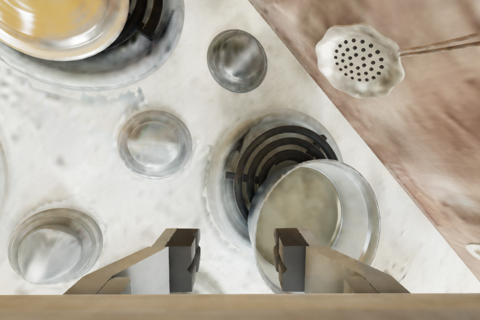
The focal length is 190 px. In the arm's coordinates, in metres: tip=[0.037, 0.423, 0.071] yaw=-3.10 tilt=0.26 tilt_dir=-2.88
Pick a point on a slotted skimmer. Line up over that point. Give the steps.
Slotted skimmer: at (358, 74)
Going straight down, the gripper lands at: (217, 205)
Gap right in the image ≈ 0.080 m
Gap up in the image ≈ 0.089 m
Image right, in the arm's axes = (cos(yaw), sin(yaw)) = (cos(-3.10), sin(-3.10)) = (-0.999, -0.042)
Image up, in the arm's axes = (-sin(yaw), cos(yaw)) = (0.042, -0.999)
Move = gap right × image right + gap up × image up = 0.080 × (-0.999, -0.042) + 0.089 × (0.042, -0.999) = (-0.076, -0.092) m
Target = tip + move = (0.037, 0.423) + (-0.076, -0.092) = (-0.039, 0.331) m
Distance to move = √((-0.076)² + (-0.092)²) = 0.119 m
Lined up before moving (within 0.02 m)? 0.119 ≥ 0.02, so no
